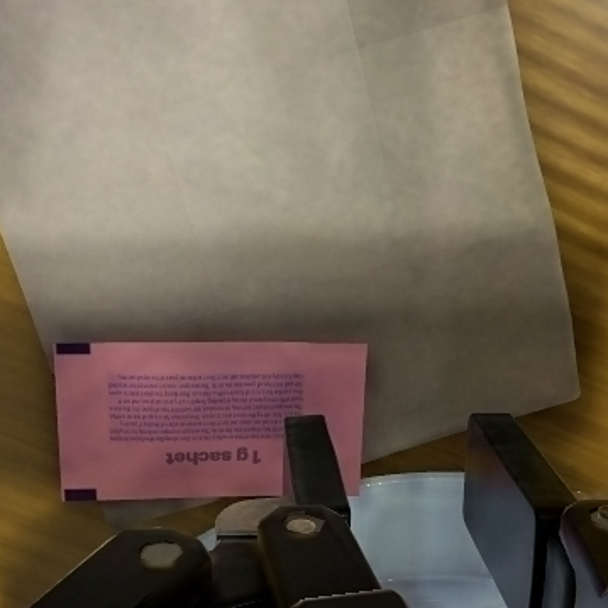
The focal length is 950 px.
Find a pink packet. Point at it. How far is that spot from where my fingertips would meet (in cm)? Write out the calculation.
Where the fingertips would meet: at (394, 460), depth ≈ 16.9 cm
Pink packet: at (205, 431), depth ≈ 19.3 cm
Forward = object depth - fingertip depth = 19.3 - 16.9 = 2.4 cm
Right of the fingertips ≈ -3.4 cm
Down from the fingertips ≈ -0.3 cm
Total distance = √(forward² + right² + down²) = √(2.4² + (-3.4)² + (-0.3)²) = 4.2 cm
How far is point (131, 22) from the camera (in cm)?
16.9
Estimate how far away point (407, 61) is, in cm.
16.8
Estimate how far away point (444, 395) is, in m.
0.194
